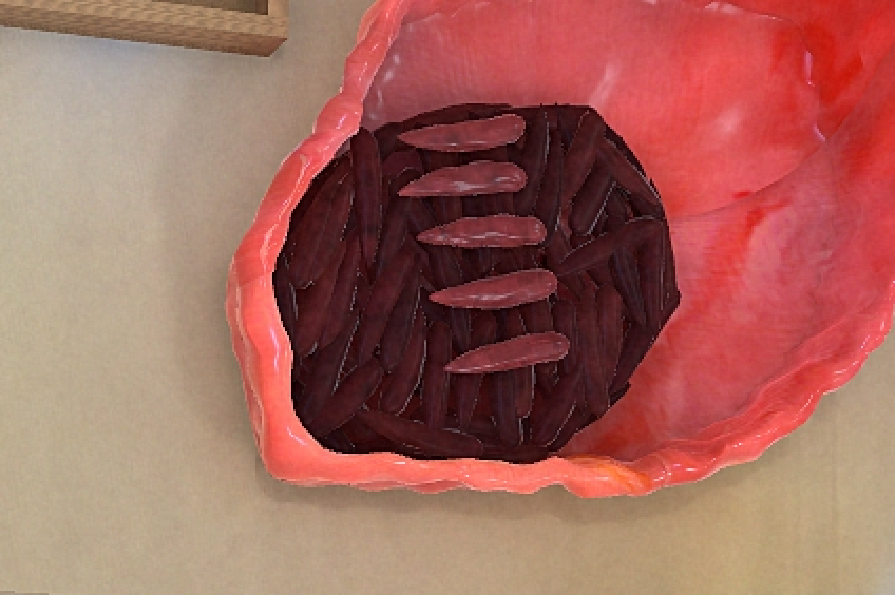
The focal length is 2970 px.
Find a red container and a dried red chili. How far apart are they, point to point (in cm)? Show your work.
Red container: at (771, 136), depth ≈ 118.5 cm
Dried red chili: at (499, 178), depth ≈ 111.0 cm
Difference in the image plane ≈ 11.6 cm
Depth difference = 118.5 - 111.0 = 7.5 cm
Distance = √(difference in the image plane² + depth difference²) = √(11.6² + 7.5²) = 13.8 cm
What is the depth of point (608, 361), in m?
1.116
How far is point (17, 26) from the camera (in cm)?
110.4
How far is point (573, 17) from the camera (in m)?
1.171
